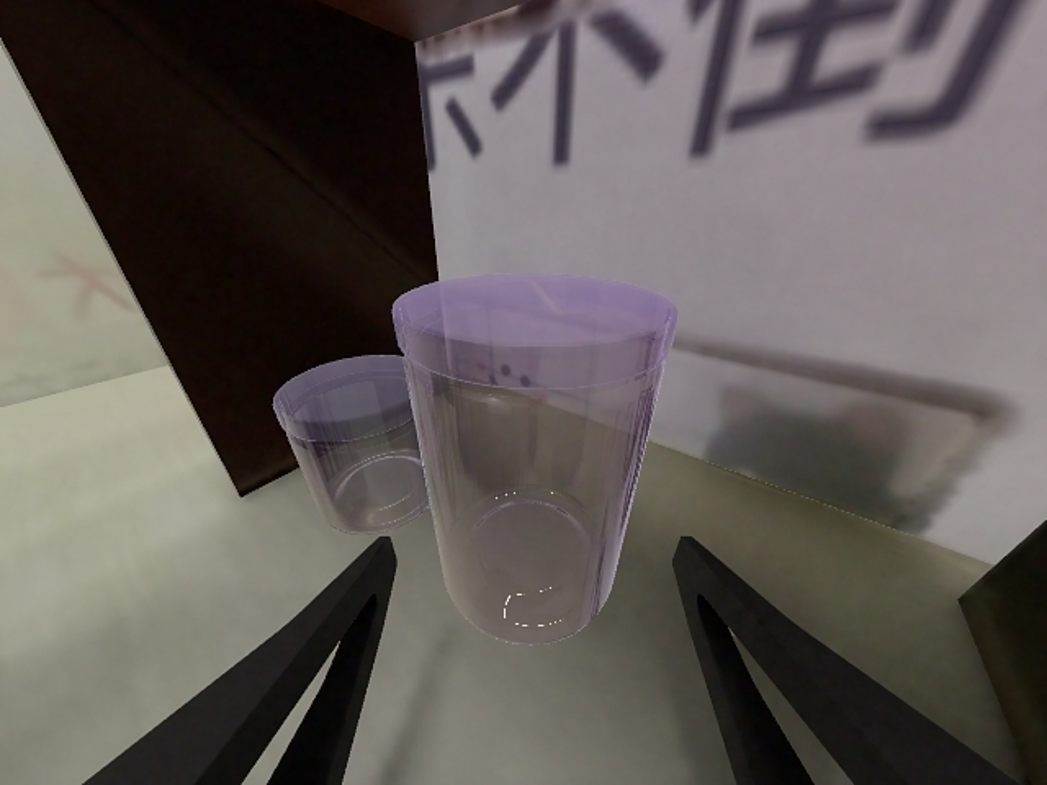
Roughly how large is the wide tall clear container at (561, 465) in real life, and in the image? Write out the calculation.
True span ≈ 15.2 cm
Edges: (527, 273), (594, 616)
Apparent span = √((594 − 527)² + (616 − 273)²) = 349 px
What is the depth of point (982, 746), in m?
0.122
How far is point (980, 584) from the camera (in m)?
0.158
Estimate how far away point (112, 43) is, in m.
0.136
